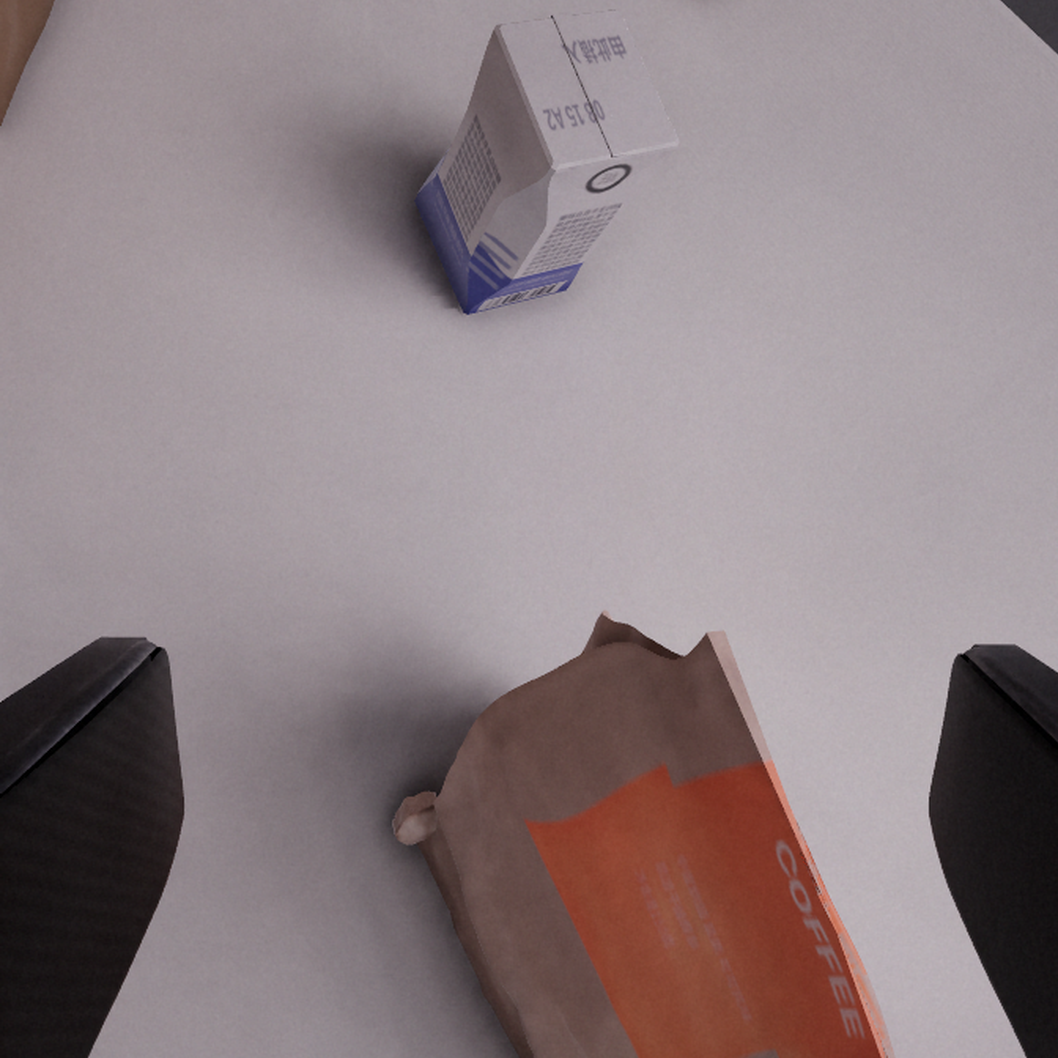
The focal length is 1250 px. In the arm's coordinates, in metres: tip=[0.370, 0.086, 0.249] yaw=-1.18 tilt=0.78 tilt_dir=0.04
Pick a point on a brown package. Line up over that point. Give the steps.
Brown package: at (668, 863)
Where the gripper would land: (253, 842)
Offset right in the picture ~ 0.076 m
Offset up in the picture ~ -0.010 m
Picture right, in the arm's axes = (cos(yaw), sin(yaw)) = (cos(-1.18), sin(-1.18)) = (0.381, -0.925)
Picture up, in the arm's axes = (-sin(yaw), cos(yaw)) = (0.925, 0.381)
Move = offset right * picture right + offset up * picture up = 0.076 * (0.381, -0.925) + (-0.010) * (0.925, 0.381) = (0.020, -0.074) m
New position = tip + move = (0.370, 0.086) + (0.020, -0.074) = (0.390, 0.012) m
Distance to move = sqrt(0.020**2 + (-0.074)**2) = 0.077 m
Lined up before the move (within 0.02 m)? 0.077 >= 0.02, so no
